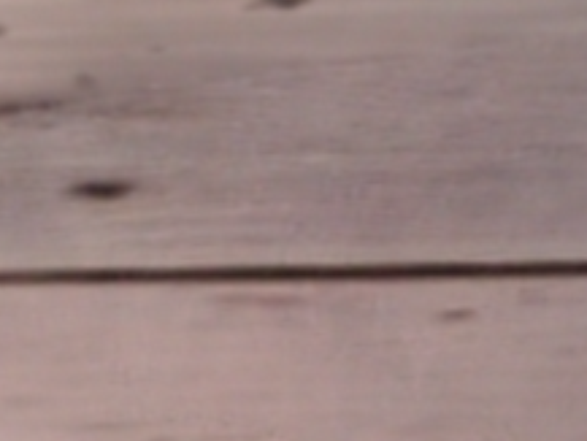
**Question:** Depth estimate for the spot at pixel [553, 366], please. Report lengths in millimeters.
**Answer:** Relative to the camera, the spot at pixel [553, 366] sits at a depth of 136 mm.

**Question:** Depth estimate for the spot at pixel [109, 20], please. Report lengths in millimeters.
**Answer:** Relative to the camera, the spot at pixel [109, 20] sits at a depth of 101 mm.

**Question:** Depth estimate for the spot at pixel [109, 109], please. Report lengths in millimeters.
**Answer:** Relative to the camera, the spot at pixel [109, 109] sits at a depth of 107 mm.

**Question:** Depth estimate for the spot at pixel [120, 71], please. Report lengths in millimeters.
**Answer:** Relative to the camera, the spot at pixel [120, 71] sits at a depth of 105 mm.

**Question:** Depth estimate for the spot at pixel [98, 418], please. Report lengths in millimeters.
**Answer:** Relative to the camera, the spot at pixel [98, 418] sits at a depth of 141 mm.

